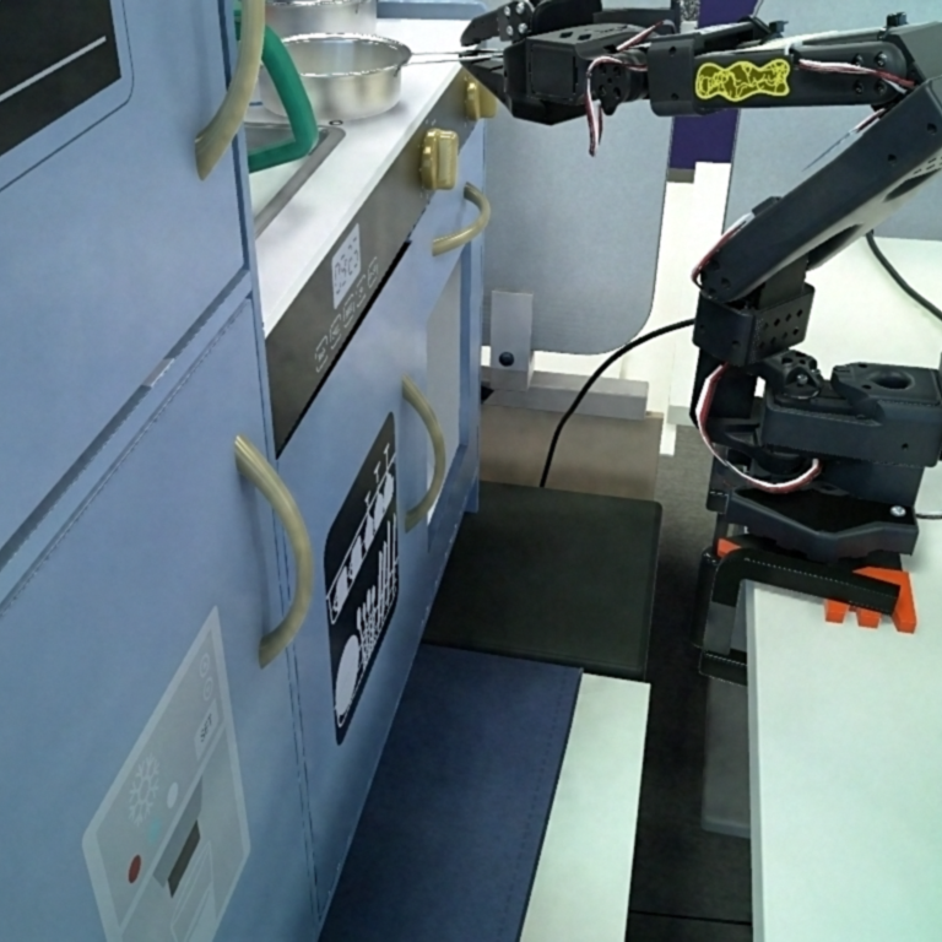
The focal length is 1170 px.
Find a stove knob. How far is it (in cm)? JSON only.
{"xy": [444, 151], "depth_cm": 74.4}
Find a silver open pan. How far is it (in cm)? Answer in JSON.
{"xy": [366, 77], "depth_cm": 69.2}
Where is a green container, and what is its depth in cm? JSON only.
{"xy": [297, 98], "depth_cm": 57.7}
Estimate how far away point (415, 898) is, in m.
0.796
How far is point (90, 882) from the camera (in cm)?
38.9
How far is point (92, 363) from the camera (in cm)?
35.1
